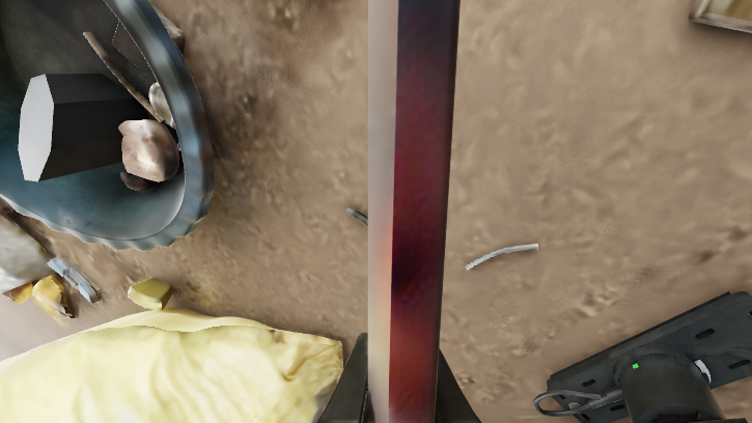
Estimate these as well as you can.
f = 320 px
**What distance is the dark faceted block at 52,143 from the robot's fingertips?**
373mm.

